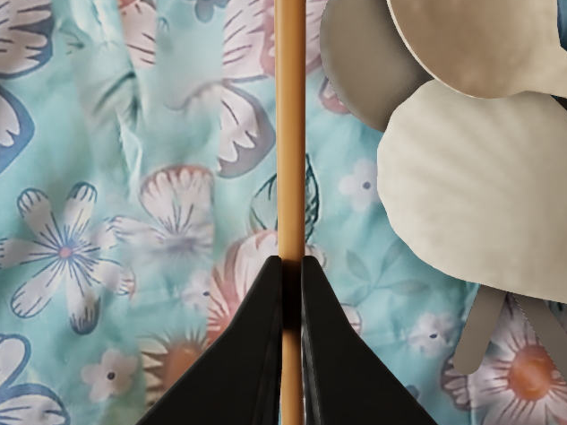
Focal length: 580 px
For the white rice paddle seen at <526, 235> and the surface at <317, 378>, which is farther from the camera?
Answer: white rice paddle seen at <526, 235>
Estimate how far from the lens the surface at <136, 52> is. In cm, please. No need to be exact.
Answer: 20
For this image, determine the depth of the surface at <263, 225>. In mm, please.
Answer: 212
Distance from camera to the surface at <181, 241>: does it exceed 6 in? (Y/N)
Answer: Y
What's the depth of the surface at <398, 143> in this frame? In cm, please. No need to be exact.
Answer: 19
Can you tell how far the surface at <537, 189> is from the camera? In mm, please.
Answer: 186
